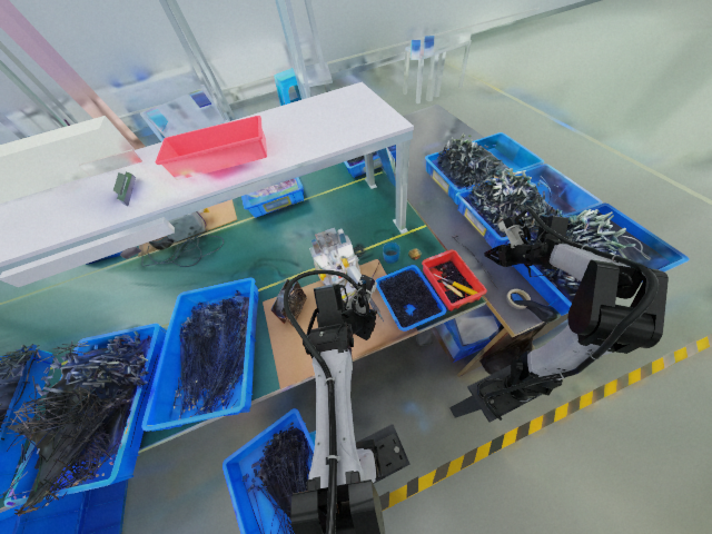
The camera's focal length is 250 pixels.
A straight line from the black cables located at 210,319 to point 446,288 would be 84.4 cm long.
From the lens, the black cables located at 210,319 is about 89.7 cm away.
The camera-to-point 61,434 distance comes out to 67.0 cm.
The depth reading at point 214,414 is 68.7 cm.
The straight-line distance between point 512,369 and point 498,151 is 112.2 cm.
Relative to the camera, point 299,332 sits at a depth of 43.0 cm.
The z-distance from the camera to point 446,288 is 89.3 cm.
